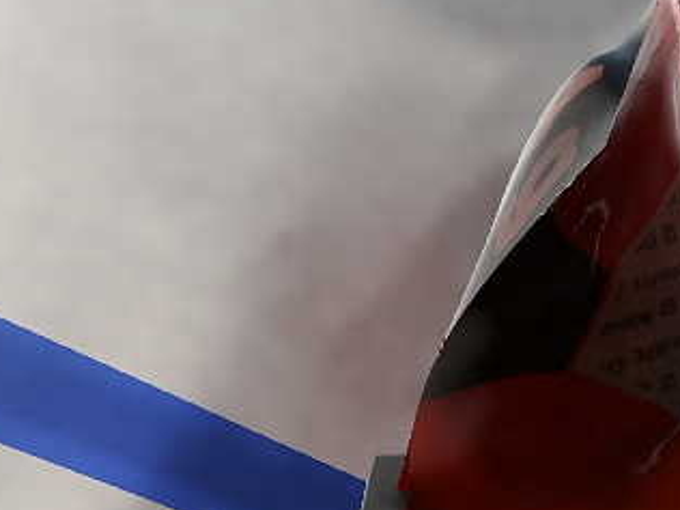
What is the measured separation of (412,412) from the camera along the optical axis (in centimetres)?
23.4

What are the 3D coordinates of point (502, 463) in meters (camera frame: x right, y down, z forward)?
(0.023, 0.030, 0.124)

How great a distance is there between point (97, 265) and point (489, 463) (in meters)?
0.112

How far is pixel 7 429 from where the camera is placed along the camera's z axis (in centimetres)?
19.5

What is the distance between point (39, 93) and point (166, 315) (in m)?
0.054

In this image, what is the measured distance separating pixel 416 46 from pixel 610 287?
144mm

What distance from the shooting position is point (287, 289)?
22.2 centimetres

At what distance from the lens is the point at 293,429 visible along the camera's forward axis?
0.724 ft

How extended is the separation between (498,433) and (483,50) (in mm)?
150

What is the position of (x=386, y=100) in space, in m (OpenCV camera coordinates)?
(0.012, -0.040, 0.235)

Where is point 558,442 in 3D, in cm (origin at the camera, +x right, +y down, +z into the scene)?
(3.0, 2.6, 11.9)

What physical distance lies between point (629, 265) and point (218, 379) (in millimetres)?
127

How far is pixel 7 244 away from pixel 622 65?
0.139 metres

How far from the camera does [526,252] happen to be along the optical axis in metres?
0.110

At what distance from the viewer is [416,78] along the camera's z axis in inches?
9.39

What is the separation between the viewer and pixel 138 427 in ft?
0.675

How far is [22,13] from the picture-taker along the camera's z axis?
201 millimetres

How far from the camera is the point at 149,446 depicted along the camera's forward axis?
20.7 centimetres
